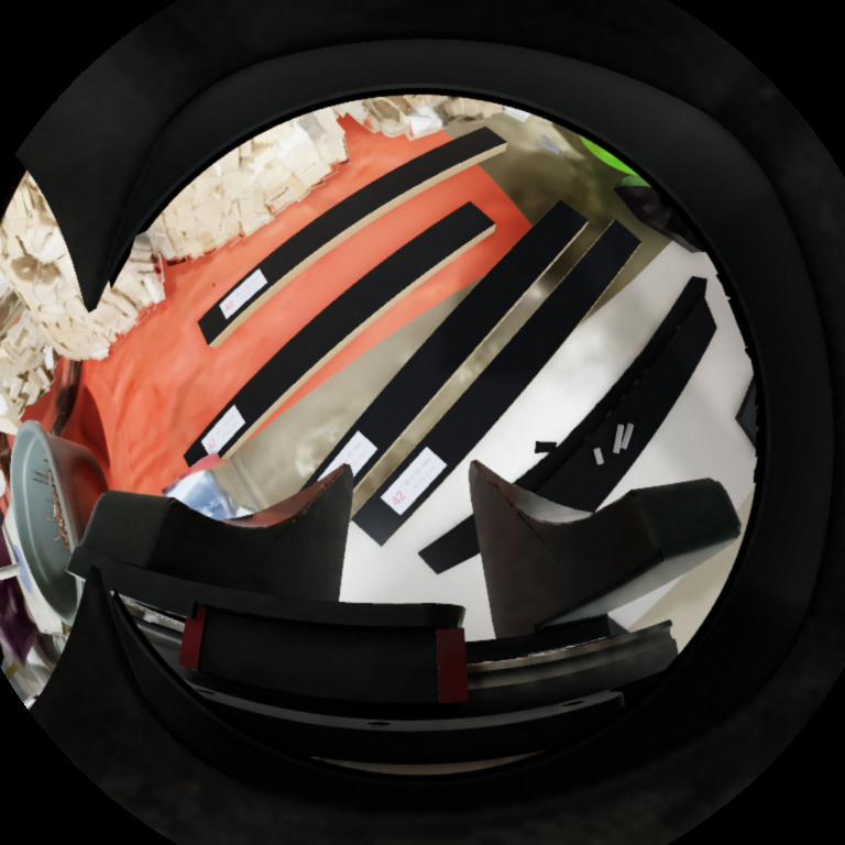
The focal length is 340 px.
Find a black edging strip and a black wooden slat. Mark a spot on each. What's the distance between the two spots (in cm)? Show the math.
Black edging strip: at (573, 480), depth ≈ 28.6 cm
Black wooden slat: at (523, 359), depth ≈ 28.8 cm
Difference across the image ≈ 12.1 cm
Depth difference = 28.8 - 28.6 = 0.2 cm
Distance = √(difference across the image² + depth difference²) = √(12.1² + 0.2²) = 12.1 cm
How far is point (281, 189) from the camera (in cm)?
29.0
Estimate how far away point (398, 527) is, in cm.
29.5
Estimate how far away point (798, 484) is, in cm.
0.9
